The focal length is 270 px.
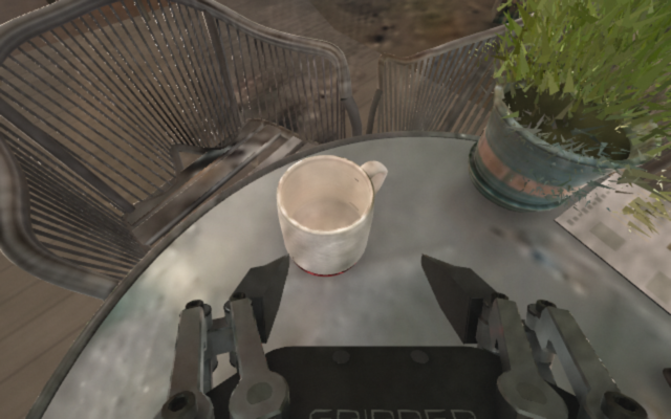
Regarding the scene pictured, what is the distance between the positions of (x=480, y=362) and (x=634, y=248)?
0.404 m

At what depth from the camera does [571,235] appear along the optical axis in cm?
32.4

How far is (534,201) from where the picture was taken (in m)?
0.314

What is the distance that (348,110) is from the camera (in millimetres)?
654

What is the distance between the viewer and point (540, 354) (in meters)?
0.086

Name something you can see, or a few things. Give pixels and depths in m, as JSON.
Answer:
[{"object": "chair", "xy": [226, 158], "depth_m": 0.732}, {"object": "blue green plant pot", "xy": [561, 140], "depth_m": 0.278}, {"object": "white cup", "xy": [312, 199], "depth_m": 0.314}]

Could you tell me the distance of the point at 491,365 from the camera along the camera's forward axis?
0.065m

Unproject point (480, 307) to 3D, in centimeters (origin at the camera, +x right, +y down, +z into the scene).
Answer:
(5.4, 3.6, 9.9)

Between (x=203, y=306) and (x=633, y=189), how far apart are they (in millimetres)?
529

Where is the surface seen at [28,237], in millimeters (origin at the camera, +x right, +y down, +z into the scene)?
(-369, 33, 320)

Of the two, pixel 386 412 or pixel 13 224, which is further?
pixel 13 224

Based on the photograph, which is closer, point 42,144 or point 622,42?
point 622,42

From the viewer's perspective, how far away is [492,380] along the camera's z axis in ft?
0.200

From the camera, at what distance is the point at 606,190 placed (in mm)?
361

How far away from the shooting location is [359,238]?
0.236 metres

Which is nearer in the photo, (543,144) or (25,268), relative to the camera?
(543,144)

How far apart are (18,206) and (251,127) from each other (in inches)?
21.38

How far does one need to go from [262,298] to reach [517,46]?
317 mm
